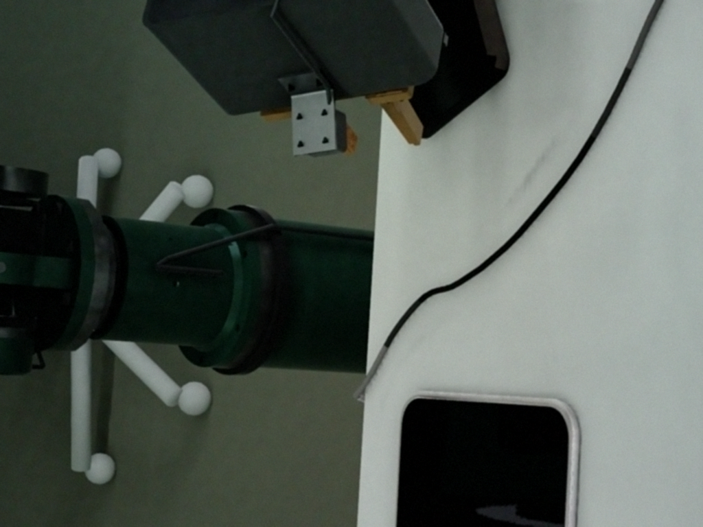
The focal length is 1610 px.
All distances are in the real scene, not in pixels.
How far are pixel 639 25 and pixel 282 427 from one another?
1664 millimetres

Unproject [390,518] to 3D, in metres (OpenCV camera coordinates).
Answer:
(0.026, 0.170, 1.073)

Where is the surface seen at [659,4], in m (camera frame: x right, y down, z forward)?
(0.174, -0.146, 0.908)

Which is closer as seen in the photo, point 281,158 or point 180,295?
point 180,295

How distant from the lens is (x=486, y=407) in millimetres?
994

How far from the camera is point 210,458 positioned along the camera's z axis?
2.69 meters

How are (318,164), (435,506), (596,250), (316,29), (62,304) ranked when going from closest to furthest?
(316,29), (596,250), (435,506), (62,304), (318,164)

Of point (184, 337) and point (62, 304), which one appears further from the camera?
point (184, 337)

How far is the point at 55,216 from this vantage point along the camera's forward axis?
49.77 inches

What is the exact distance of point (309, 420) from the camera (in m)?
2.46

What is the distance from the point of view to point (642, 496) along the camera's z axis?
891mm

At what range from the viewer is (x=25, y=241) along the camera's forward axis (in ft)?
3.96

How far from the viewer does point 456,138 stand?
1.05m

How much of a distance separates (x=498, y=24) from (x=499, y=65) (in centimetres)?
3.0

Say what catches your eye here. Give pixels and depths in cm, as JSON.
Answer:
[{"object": "black cable", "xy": [587, 143], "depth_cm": 94.4}]

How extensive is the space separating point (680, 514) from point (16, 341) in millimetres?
551

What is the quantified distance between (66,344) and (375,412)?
0.29 metres

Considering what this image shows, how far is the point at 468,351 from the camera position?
102.3cm
